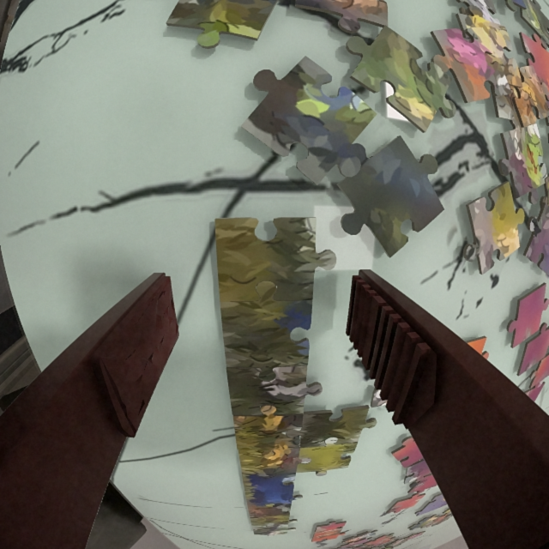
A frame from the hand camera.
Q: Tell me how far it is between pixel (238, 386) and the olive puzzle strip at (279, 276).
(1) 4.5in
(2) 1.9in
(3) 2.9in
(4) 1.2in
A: 2
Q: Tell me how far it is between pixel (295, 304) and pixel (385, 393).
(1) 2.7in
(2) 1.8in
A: 2
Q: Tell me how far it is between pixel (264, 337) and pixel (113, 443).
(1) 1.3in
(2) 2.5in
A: 2
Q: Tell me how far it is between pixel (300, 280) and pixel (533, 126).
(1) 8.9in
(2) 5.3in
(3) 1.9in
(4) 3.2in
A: 2
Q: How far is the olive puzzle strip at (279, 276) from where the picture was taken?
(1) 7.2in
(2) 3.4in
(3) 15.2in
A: 2
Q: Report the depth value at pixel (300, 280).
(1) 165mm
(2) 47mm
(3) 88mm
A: 3
